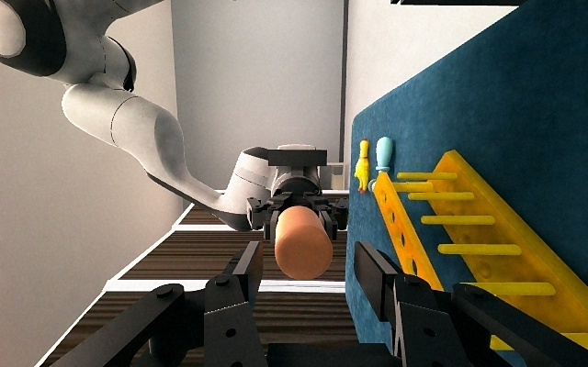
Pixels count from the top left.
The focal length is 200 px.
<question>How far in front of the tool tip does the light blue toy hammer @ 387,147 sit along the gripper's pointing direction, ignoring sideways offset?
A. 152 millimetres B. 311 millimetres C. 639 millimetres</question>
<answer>B</answer>
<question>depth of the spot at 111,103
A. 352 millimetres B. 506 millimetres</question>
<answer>A</answer>
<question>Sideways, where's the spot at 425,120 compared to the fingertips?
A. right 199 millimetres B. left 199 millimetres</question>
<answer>A</answer>
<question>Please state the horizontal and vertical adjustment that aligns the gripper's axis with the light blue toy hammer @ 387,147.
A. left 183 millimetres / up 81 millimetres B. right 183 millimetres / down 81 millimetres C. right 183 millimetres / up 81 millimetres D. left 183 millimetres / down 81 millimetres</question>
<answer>C</answer>
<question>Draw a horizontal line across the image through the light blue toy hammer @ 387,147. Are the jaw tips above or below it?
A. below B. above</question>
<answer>A</answer>
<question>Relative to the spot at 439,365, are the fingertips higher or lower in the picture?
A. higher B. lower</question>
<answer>A</answer>
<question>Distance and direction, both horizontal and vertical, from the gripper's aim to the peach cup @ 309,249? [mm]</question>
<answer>right 1 millimetre; up 2 millimetres</answer>
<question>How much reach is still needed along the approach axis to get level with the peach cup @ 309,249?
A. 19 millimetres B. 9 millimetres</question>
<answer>B</answer>
